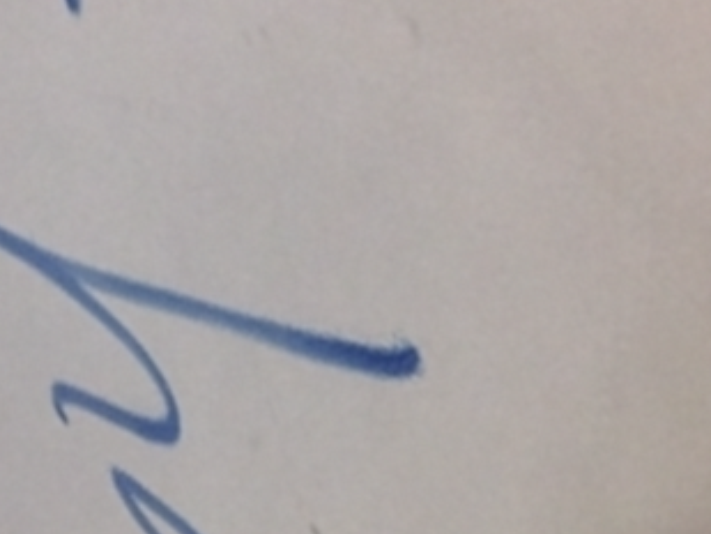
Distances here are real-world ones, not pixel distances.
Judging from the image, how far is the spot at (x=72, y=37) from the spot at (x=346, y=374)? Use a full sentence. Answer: The segment joining the spot at (x=72, y=37) and the spot at (x=346, y=374) has a length of 38mm.
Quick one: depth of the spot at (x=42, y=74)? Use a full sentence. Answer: From the viewpoint of this photo, the spot at (x=42, y=74) is 135mm away.
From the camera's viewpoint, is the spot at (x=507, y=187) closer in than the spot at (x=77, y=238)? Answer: Yes
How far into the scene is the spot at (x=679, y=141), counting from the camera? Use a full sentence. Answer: The camera is separated from the spot at (x=679, y=141) by 80mm.
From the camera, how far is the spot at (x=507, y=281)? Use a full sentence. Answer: The photo places the spot at (x=507, y=281) at a depth of 95mm.
